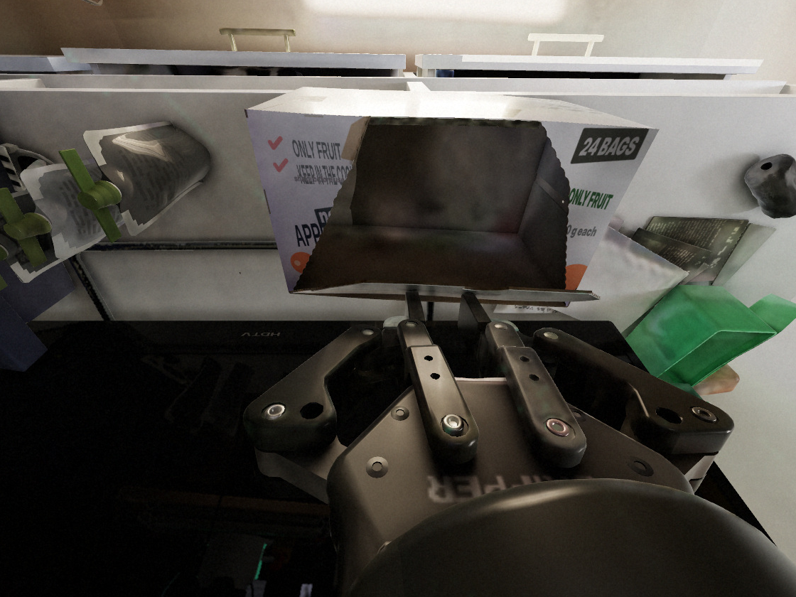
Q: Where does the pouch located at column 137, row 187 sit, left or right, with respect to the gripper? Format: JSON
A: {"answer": "left"}
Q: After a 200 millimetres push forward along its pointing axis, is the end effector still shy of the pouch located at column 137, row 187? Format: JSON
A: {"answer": false}
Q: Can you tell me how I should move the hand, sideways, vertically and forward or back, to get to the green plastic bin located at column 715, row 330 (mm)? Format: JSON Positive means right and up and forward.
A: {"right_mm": 346, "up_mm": -99, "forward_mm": 144}
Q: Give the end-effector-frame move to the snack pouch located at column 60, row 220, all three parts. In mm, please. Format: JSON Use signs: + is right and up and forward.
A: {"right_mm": -308, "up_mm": 33, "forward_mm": 110}
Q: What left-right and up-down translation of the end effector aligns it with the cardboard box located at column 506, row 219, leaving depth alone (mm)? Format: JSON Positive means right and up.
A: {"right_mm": 108, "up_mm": 18}
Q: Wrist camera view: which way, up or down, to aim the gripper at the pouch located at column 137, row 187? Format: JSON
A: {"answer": "up"}
